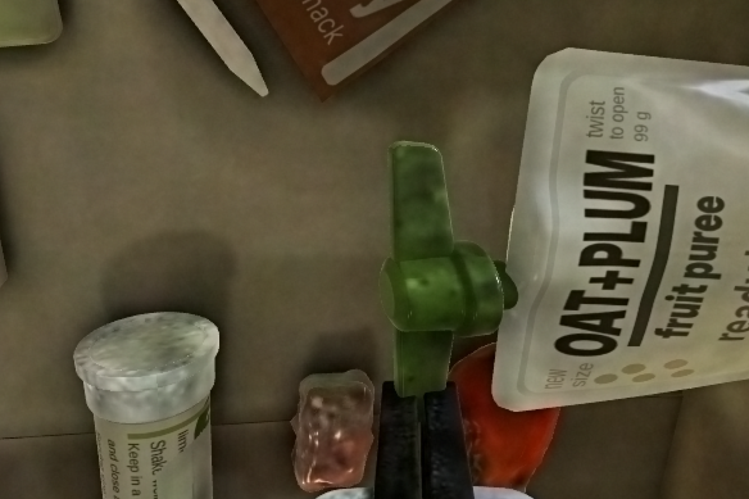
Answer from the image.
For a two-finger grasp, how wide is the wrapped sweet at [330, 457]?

Approx. 0.023 m.

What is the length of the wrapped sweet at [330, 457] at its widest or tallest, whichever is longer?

Approx. 0.033 m.

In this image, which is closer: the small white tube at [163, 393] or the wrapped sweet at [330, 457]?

The small white tube.

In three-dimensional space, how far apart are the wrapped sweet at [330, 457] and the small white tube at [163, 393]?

Approx. 0.056 m.

